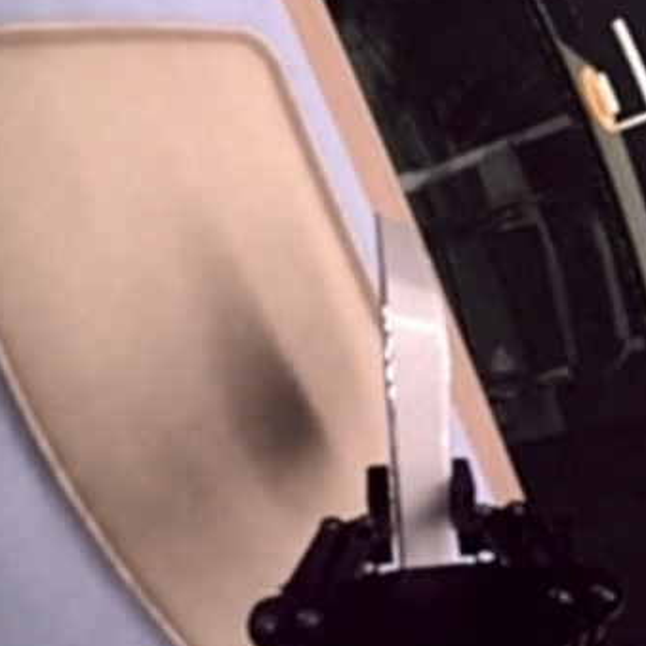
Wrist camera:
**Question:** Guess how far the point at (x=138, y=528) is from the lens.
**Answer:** approx. 22.8 cm

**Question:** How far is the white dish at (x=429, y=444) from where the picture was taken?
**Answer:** approx. 15.3 cm

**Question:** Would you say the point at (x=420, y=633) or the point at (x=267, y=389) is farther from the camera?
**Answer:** the point at (x=267, y=389)

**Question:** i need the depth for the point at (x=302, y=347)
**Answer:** approx. 33.3 cm

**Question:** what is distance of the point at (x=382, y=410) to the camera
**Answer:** approx. 38.0 cm

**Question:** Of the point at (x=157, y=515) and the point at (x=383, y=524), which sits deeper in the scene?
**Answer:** the point at (x=157, y=515)

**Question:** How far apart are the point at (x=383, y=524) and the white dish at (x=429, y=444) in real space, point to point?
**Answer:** approx. 2.8 cm

